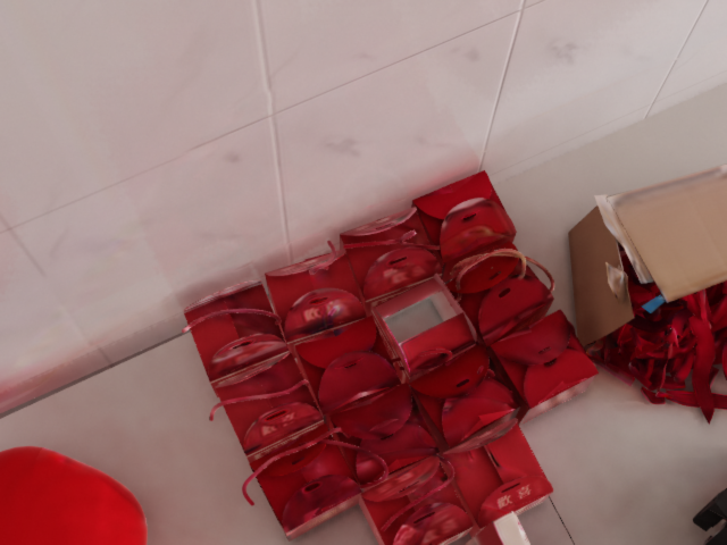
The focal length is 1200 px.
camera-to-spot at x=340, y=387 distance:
1.36 metres
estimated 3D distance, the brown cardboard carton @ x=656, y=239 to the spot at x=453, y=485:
0.36 metres
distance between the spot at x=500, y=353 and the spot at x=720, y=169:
0.32 metres
